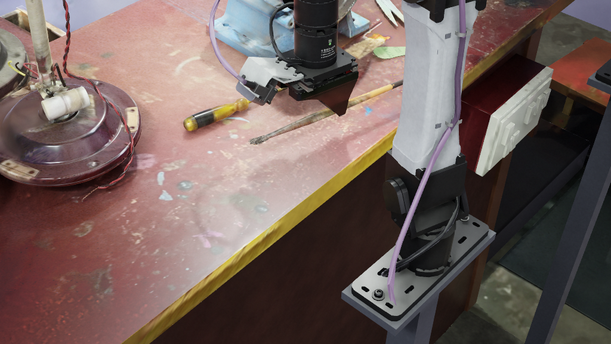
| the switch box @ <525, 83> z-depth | 5 feet. |
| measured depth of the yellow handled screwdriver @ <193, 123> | 4 feet. |
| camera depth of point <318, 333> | 5 feet. |
